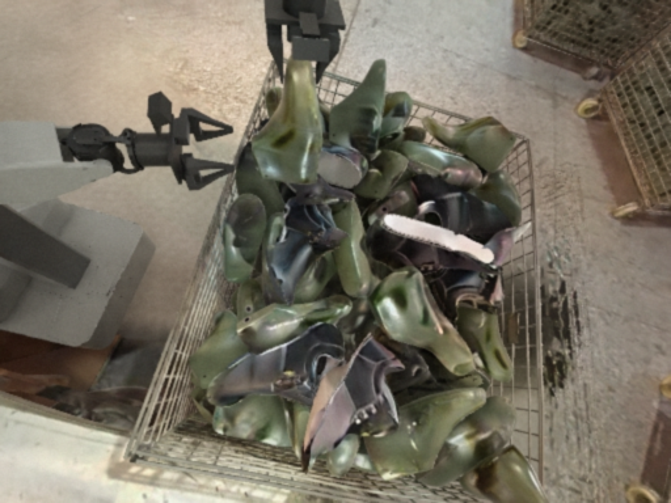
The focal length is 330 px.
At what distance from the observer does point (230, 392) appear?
0.762 m

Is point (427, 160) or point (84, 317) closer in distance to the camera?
point (427, 160)

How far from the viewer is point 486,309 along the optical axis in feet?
2.507

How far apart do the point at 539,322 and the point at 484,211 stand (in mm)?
304

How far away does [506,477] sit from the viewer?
2.043ft

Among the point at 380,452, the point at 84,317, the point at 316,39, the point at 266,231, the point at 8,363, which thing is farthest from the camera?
the point at 8,363

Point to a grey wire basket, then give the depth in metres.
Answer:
[139,451], 0.551 metres

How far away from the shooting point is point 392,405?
0.697m

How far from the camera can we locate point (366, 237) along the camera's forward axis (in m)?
0.819

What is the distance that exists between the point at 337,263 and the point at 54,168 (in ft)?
1.862

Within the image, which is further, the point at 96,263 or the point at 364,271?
the point at 96,263

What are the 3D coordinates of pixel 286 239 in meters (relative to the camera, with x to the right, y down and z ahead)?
(-0.112, -0.028, 0.754)

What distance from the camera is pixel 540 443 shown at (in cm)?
72.0

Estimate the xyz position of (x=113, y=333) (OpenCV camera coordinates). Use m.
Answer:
(-0.893, 0.329, 1.335)

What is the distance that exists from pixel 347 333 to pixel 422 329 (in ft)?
0.618

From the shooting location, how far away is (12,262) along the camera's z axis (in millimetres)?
928

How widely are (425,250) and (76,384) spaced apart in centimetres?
146.3

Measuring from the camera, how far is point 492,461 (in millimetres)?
653
